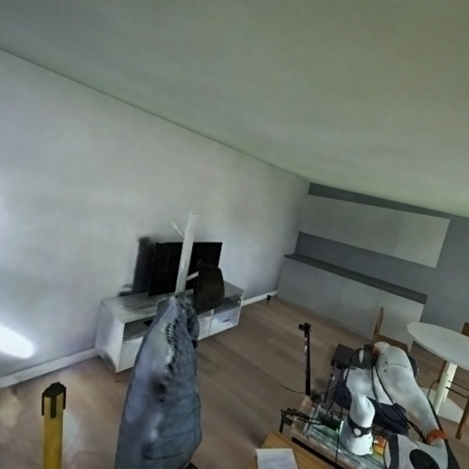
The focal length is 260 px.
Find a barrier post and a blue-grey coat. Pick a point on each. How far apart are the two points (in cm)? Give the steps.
Barrier post: at (54, 420), depth ~ 104.3 cm
Blue-grey coat: at (160, 377), depth ~ 96.7 cm
Offset in the image plane ~ 50.8 cm
Depth offset = 104.3 - 96.7 = 7.6 cm
Total distance = sqrt(offset in the image plane**2 + depth offset**2) = sqrt(50.8**2 + 7.6**2) = 51.4 cm
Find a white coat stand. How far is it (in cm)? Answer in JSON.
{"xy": [188, 239], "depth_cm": 109.8}
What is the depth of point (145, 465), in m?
0.90
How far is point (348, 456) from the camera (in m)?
1.28
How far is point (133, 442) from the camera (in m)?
0.94
